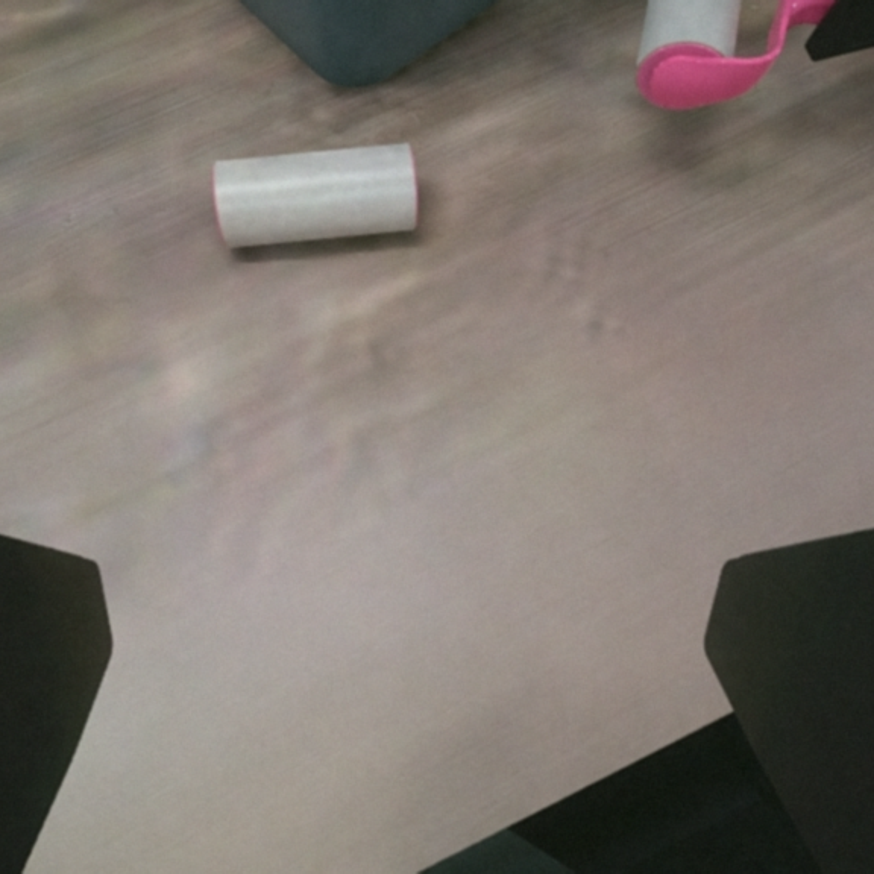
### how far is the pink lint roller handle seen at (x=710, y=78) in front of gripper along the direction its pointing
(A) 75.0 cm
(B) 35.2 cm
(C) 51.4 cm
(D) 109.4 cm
B

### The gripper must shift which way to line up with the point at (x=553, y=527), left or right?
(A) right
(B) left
A

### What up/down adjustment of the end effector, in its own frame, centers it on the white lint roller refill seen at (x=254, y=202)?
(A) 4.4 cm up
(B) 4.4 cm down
B

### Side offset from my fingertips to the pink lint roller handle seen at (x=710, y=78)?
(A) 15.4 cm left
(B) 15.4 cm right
B

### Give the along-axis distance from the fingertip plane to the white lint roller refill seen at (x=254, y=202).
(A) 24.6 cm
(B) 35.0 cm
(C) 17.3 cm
B

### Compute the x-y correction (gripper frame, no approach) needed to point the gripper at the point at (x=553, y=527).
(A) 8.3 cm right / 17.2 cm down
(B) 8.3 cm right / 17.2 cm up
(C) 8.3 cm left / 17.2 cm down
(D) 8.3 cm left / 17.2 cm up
A

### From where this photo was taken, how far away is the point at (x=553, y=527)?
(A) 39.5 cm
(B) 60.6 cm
A

